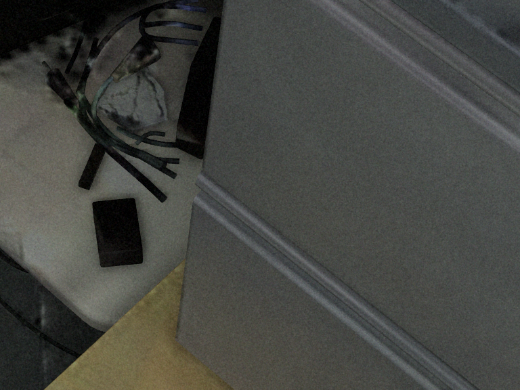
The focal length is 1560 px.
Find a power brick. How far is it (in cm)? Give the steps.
Pixel: (107, 213)
Edge pixels: (113, 199), (122, 265)
Size in pixels = sqrt((122 - 113)^2 + (265 - 199)^2) = 67 px
Real size ≈ 6.8 cm
Depth = focal length * real size / size in pixels = 1560 * 6.8 / 67 = 158.3 cm
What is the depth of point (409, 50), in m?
0.805
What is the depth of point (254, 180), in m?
1.024
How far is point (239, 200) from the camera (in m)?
1.062
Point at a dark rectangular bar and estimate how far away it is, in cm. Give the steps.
Pixel: (82, 182)
Edge pixels: (83, 188), (100, 146)
Size in pixels = sqrt((100 - 83)^2 + (188 - 146)^2) = 45 px
Real size ≈ 5.0 cm
Depth = focal length * real size / size in pixels = 1560 * 5.0 / 45 = 173.3 cm
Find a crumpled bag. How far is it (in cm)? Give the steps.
Pixel: (137, 101)
Edge pixels: (104, 116), (164, 91)
Size in pixels = sqrt((164 - 104)^2 + (116 - 91)^2) = 65 px
Real size ≈ 7.2 cm
Depth = focal length * real size / size in pixels = 1560 * 7.2 / 65 = 172.8 cm
